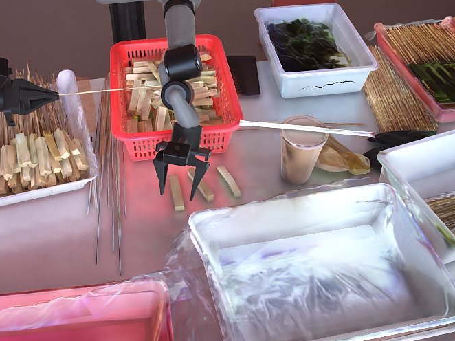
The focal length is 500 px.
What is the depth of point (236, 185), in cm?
102.7
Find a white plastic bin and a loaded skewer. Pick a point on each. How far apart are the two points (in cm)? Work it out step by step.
White plastic bin: pixel (284, 82), depth ≈ 120.8 cm
Loaded skewer: pixel (40, 142), depth ≈ 102.4 cm
Offset across the image ≈ 55.4 cm
Depth offset = 120.8 − 102.4 = 18.4 cm
Distance = √(offset across the image² + depth offset²) = √(55.4² + 18.4²) = 58.4 cm
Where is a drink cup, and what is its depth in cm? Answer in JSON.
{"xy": [295, 166], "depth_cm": 100.3}
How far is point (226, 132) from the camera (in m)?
1.022
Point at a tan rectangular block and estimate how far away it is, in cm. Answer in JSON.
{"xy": [181, 205], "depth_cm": 99.5}
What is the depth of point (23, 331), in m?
0.805
